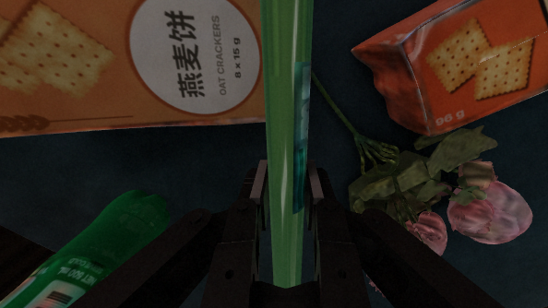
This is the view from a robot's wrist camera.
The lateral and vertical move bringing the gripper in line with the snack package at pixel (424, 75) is 9.5 cm to the right and 5.9 cm up.
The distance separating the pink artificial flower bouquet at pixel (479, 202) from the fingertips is 17.2 cm.
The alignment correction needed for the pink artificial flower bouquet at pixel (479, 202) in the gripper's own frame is 16.4 cm to the right and 4.5 cm down.
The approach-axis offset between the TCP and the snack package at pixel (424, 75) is 3.6 cm.
